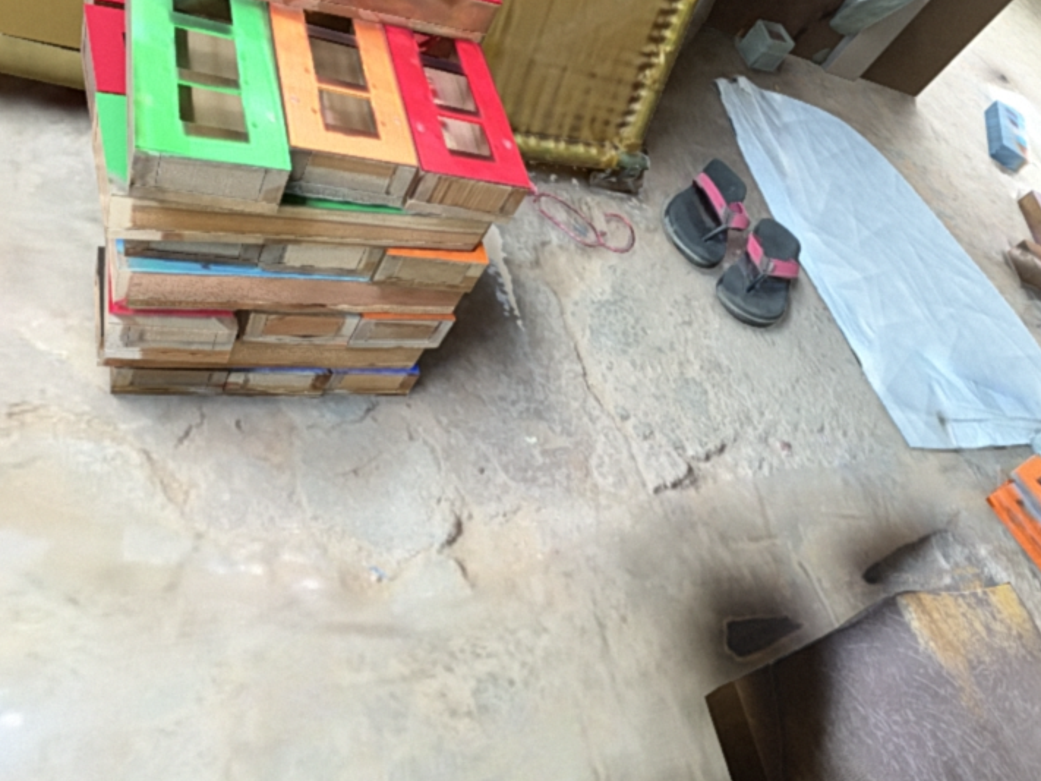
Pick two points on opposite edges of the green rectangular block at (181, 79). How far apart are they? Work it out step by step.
True size ~ 8.4 cm
Endpoints: (126, 80), (276, 78)
Apparent size = sqrt((276 - 126)**2 + (80 - 78)**2) = 150 px
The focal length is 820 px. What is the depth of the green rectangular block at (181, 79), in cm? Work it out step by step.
Distance = focal length * true size / apparent size = 820 * 8.4 / 150 = 45.9 cm
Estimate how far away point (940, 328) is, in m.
1.295
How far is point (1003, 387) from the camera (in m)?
1.283
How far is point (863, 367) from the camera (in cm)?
114.8
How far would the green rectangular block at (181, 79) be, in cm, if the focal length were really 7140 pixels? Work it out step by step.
Distance = focal length * true size / apparent size = 7140 * 8.4 / 150 = 399.8 cm
